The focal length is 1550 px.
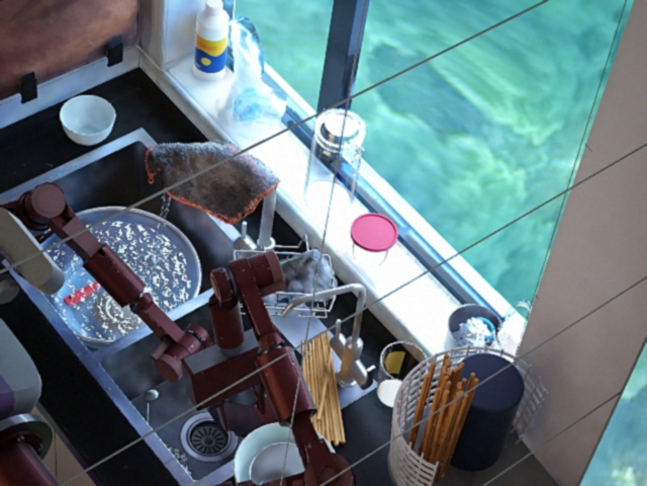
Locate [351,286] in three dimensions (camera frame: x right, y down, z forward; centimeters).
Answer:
(4.7, 7.3, 264.0)

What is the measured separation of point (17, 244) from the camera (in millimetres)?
2262

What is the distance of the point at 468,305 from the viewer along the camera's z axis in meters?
2.805

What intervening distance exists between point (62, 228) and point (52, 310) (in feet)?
0.787

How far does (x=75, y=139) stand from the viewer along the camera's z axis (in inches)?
122.42

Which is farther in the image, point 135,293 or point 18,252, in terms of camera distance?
point 135,293

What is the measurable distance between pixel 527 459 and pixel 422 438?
17.7 centimetres

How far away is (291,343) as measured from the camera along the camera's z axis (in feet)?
9.503

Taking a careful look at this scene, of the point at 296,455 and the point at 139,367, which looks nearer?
the point at 296,455

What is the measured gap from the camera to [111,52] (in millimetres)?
3075

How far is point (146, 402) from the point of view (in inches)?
118.19

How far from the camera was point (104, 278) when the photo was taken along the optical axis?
271.7cm

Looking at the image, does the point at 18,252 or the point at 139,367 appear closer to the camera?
the point at 18,252

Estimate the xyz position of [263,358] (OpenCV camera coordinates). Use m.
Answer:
(-0.089, 0.171, 2.283)

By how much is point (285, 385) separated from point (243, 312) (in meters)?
0.754

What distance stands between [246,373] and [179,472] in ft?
1.087

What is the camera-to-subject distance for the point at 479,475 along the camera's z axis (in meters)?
2.292

